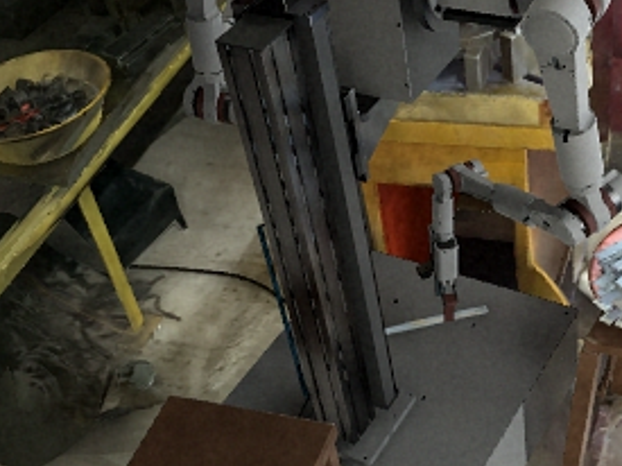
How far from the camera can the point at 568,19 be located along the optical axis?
4.409ft

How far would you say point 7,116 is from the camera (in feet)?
8.442

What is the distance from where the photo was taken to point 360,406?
1922mm

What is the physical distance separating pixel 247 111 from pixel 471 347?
83.6 cm

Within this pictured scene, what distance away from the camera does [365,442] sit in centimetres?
194.4

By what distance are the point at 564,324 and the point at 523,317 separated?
0.086m

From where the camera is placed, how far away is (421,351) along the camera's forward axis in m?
2.118

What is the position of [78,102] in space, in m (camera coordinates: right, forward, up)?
(-0.565, 2.573, 0.312)

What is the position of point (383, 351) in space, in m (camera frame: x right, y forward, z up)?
(0.133, 1.878, -0.219)

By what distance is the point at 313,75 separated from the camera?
1.503 meters

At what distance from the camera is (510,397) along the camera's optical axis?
198.3cm

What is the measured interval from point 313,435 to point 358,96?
58.8cm

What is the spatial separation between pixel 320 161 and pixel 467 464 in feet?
2.179

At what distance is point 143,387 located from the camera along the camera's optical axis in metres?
2.711

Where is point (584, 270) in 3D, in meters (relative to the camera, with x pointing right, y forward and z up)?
(0.737, 2.750, -0.102)

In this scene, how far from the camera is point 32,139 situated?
96.00 inches

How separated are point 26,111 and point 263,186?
1204 millimetres

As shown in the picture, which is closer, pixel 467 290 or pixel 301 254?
pixel 301 254

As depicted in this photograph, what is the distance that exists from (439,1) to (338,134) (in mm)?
243
